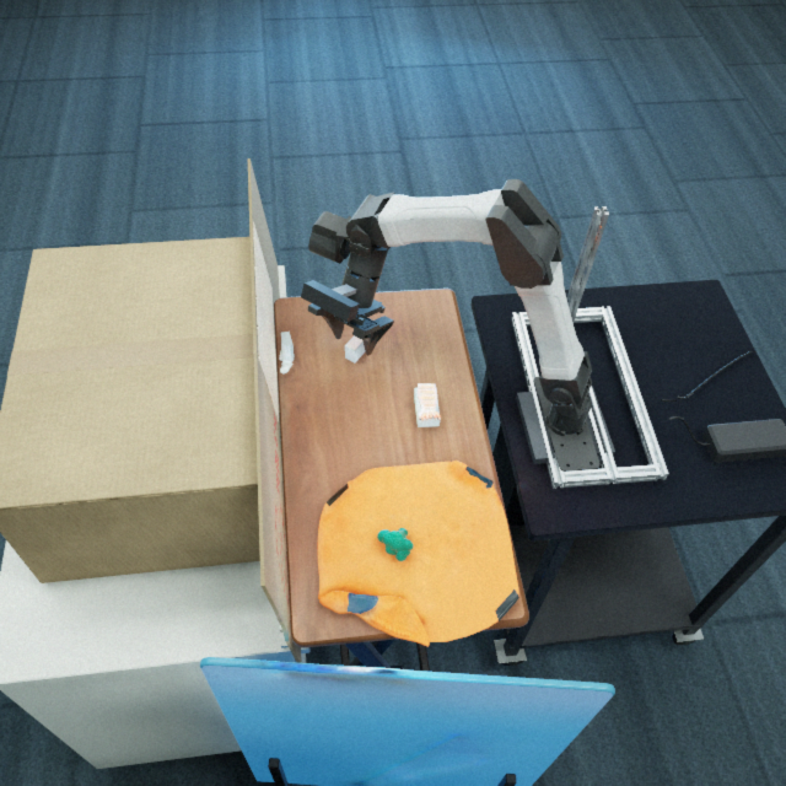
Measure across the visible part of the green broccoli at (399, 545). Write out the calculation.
Actual size ≈ 4.5 cm
Edge pixels: (390, 530), (406, 556)
Size in the image = √((406 − 390)² + (556 − 530)²) = 31 px
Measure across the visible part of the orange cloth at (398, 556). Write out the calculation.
Actual size ≈ 29.1 cm
Edge pixels: (318, 564), (511, 547)
Size in the image = √((511 − 318)² + (564 − 547)²) = 194 px
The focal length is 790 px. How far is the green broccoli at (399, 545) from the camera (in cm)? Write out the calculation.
Depth = focal length × actual size / size in the image = 790 × 4.5 / 31 = 114.7 cm
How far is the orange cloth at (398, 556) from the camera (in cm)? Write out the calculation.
Depth = focal length × actual size / size in the image = 790 × 29.1 / 194 = 118.5 cm
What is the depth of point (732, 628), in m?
1.944
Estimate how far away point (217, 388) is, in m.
1.180
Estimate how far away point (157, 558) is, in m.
1.224
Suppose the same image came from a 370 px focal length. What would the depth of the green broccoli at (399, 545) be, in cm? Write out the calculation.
Depth = focal length × actual size / size in the image = 370 × 4.5 / 31 = 53.7 cm
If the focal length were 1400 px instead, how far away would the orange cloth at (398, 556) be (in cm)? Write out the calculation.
Depth = focal length × actual size / size in the image = 1400 × 29.1 / 194 = 210.0 cm
